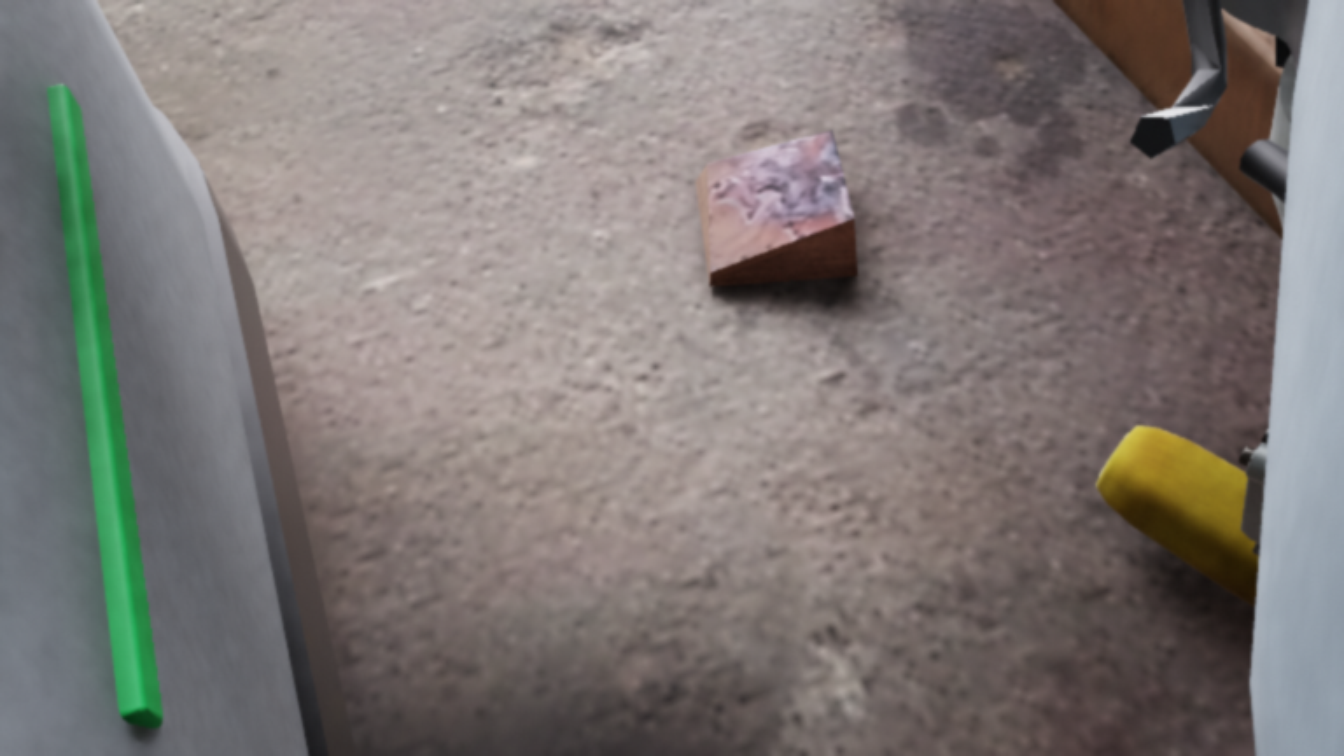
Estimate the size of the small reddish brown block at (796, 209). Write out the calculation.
Actual size ≈ 6.6 cm
Opposite edges: (700, 222), (850, 202)
Apparent size = √((850 - 700)² + (222 - 202)²) = 151 px
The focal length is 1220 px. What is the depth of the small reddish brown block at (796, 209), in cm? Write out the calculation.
Distance from the camera = focal length · actual size / apparent size = 1220 · 6.6 / 151 = 53.3 cm
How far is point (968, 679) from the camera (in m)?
0.42
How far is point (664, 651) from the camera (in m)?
0.43
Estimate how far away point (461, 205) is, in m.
0.54
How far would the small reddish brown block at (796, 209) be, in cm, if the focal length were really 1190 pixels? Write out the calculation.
Distance from the camera = focal length · actual size / apparent size = 1190 · 6.6 / 151 = 52.0 cm
